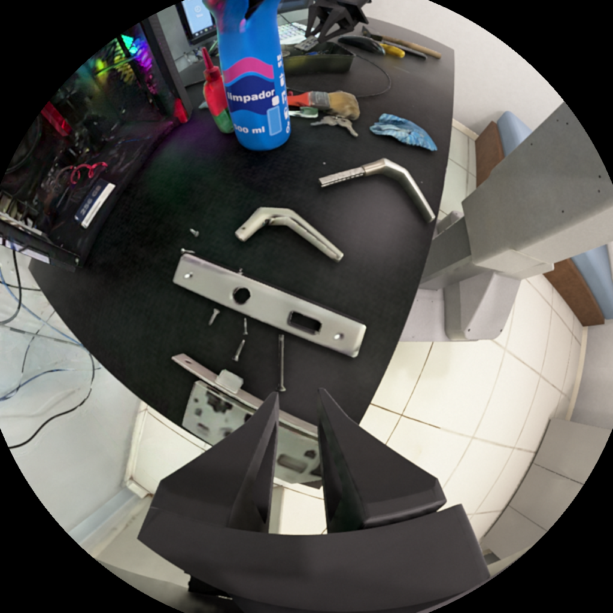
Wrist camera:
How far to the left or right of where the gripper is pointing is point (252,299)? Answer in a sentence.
Relative to the jaws, the side-to-side position of point (252,299) is 4.0 cm to the left.
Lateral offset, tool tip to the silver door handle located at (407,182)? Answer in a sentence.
Taken left-right from the claw, the silver door handle located at (407,182) is located 11.9 cm to the right.
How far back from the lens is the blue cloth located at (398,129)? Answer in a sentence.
Along the camera's viewing axis, the blue cloth located at (398,129) is 22.7 cm out.
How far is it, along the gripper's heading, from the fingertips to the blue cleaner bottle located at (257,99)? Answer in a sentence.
For the fingertips to be even with the blue cleaner bottle located at (257,99), the arm must advance 12.1 cm.
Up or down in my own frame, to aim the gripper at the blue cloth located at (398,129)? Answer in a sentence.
For pointing at the blue cloth located at (398,129), the required vertical shift in gripper coordinates is up.
